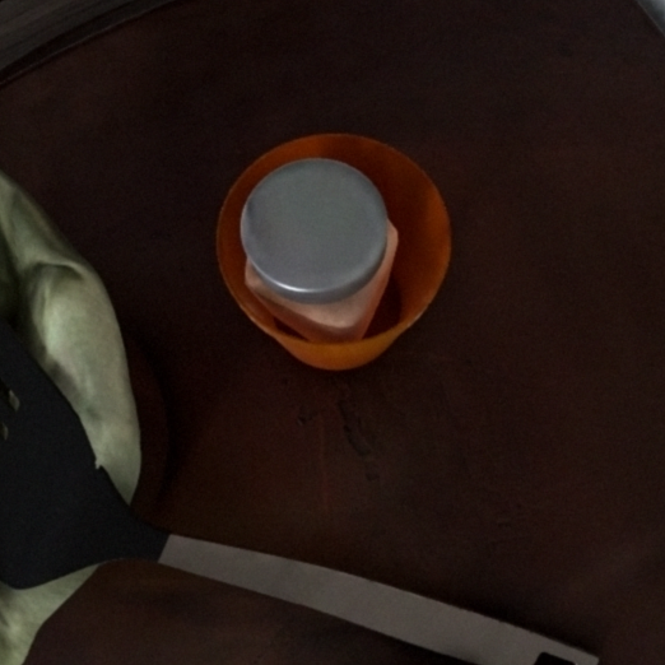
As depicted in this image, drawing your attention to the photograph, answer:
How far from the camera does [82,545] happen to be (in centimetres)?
15.5

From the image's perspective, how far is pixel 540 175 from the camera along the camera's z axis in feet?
0.94

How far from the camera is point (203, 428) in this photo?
25.8 centimetres

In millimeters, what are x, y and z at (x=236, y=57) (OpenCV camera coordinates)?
(-53, -158, 307)

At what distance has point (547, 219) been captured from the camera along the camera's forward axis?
0.28 metres

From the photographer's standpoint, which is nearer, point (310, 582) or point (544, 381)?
point (310, 582)

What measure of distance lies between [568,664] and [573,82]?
311mm

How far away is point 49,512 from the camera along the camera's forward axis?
0.499ft

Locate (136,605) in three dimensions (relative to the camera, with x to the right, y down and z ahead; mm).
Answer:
(-91, 125, 238)

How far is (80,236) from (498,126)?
0.746 ft

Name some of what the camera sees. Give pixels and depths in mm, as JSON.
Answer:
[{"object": "black slotted spatula", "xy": [54, 460], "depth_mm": 155}]

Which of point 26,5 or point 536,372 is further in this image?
point 26,5

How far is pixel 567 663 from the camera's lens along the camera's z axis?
0.23m

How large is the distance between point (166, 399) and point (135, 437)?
0.316 feet

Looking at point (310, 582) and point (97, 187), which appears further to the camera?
point (97, 187)

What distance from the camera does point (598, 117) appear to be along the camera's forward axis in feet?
0.97

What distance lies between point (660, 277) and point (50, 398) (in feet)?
0.93

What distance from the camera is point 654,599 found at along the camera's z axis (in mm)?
234
